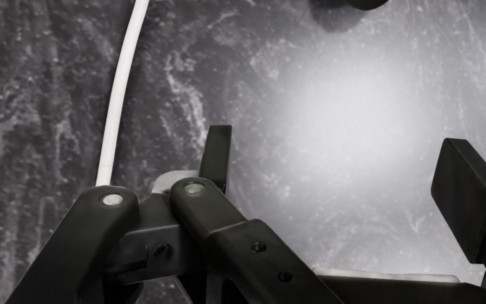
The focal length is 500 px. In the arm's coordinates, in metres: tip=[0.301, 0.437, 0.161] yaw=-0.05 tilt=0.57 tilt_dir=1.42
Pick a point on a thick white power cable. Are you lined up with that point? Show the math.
Thick white power cable: at (117, 92)
Going straight down, the gripper lands at: (268, 170)
Gap right in the picture ≈ -0.102 m
Gap up in the picture ≈ 0.043 m
Picture right, in the arm's axes = (cos(yaw), sin(yaw)) = (cos(-0.05), sin(-0.05)) = (0.999, -0.050)
Picture up, in the arm's axes = (-sin(yaw), cos(yaw)) = (0.050, 0.999)
Move = gap right · picture right + gap up · picture up = -0.102 · (0.999, -0.050) + 0.043 · (0.050, 0.999) = (-0.100, 0.048) m
Goal = tip + move = (0.301, 0.437) + (-0.100, 0.048) = (0.201, 0.485) m
Length of the move = √((-0.100)² + 0.048²) = 0.111 m
Lined up (within 0.02 m)? 0.111 ≥ 0.02, so no
